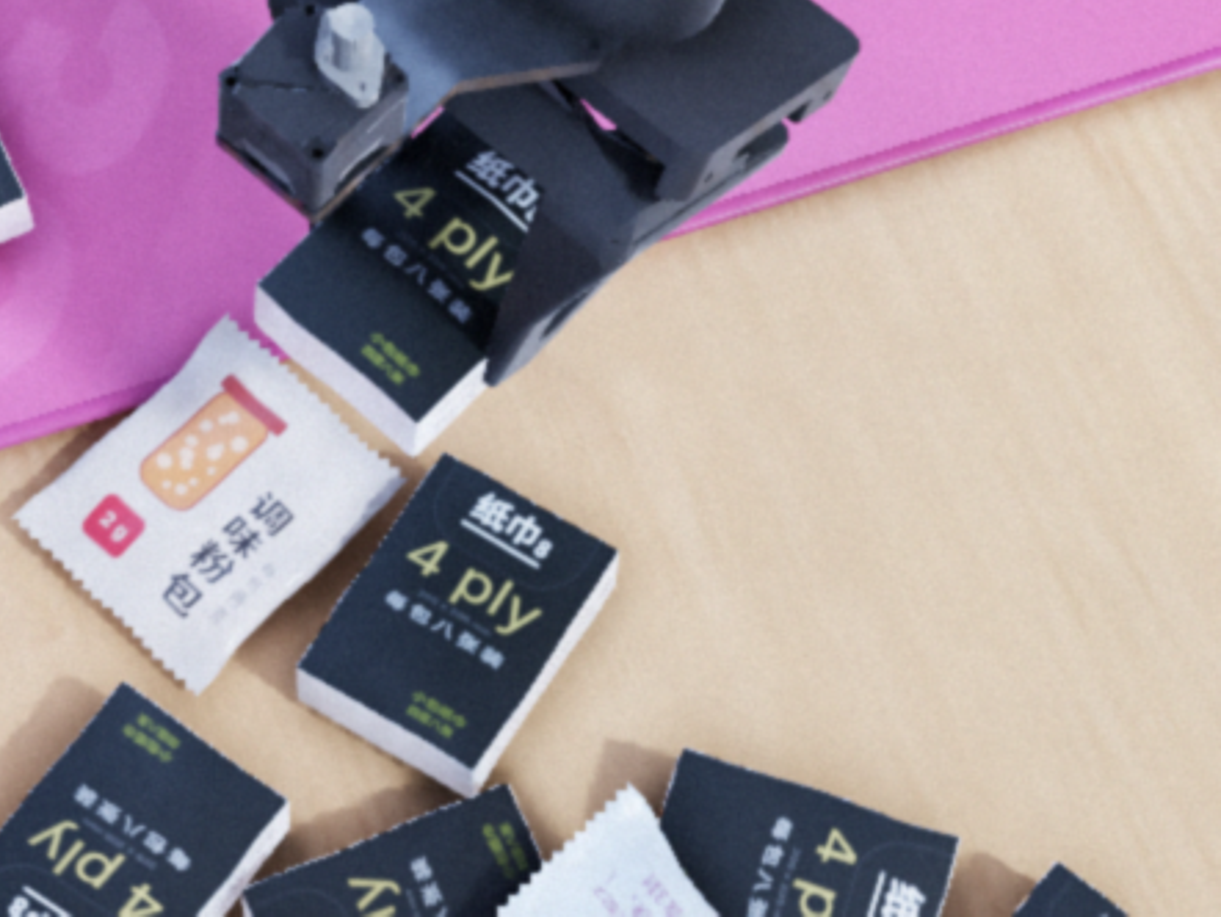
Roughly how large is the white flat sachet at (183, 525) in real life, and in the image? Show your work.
Actual span ≈ 7.0 cm
Opposite edges: (104, 607), (311, 395)
Span in pixels = √((311 - 104)² + (607 - 395)²) = 296 px
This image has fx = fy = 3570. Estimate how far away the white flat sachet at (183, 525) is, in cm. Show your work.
Distance = focal length · actual span / span in pixels = 3570 · 7.0 / 296 = 84.4 cm
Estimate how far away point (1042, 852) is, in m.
0.797
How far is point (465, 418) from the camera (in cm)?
84.4
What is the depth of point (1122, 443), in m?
0.840
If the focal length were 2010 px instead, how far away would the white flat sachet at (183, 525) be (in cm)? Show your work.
Distance = focal length · actual span / span in pixels = 2010 · 7.0 / 296 = 47.5 cm
